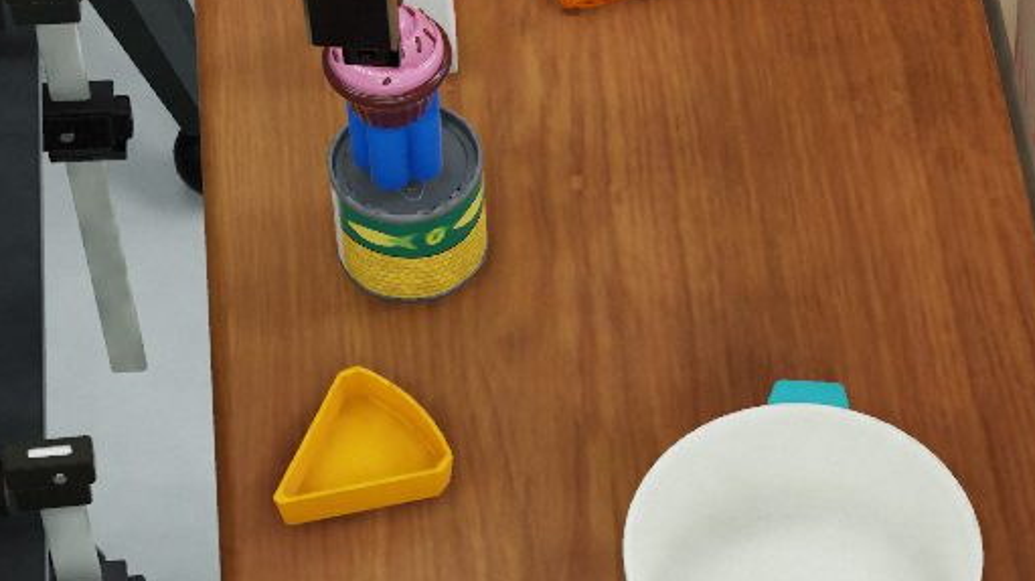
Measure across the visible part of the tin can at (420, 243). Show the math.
True span: about 6.3 cm
Edges: (338, 256), (487, 234)
Span in pixels = sqrt((487 - 338)^2 + (256 - 234)^2) = 151 px
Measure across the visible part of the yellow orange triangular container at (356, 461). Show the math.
True span: about 5.3 cm
Edges: (306, 435), (424, 497)
Span in pixels = sqrt((424 - 306)^2 + (497 - 435)^2) = 133 px
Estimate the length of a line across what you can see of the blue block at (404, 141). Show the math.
True span: about 3.9 cm
Edges: (350, 148), (441, 137)
Span in pixels = sqrt((441 - 350)^2 + (148 - 137)^2) = 92 px
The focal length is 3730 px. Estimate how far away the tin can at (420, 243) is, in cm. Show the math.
Distance = focal length * true span / span in pixels = 3730 * 6.3 / 151 = 155.6 cm
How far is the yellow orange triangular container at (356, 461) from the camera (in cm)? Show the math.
Distance = focal length * true span / span in pixels = 3730 * 5.3 / 133 = 148.6 cm
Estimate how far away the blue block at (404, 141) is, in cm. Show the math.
Distance = focal length * true span / span in pixels = 3730 * 3.9 / 92 = 158.1 cm
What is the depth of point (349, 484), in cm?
149.0
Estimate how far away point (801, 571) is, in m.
1.448
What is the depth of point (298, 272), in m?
1.568
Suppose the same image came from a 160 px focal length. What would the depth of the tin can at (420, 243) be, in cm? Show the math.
Distance = focal length * true span / span in pixels = 160 * 6.3 / 151 = 6.7 cm
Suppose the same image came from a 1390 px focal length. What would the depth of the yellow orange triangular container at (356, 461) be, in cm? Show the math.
Distance = focal length * true span / span in pixels = 1390 * 5.3 / 133 = 55.4 cm
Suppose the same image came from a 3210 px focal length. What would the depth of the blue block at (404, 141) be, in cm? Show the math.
Distance = focal length * true span / span in pixels = 3210 * 3.9 / 92 = 136.1 cm
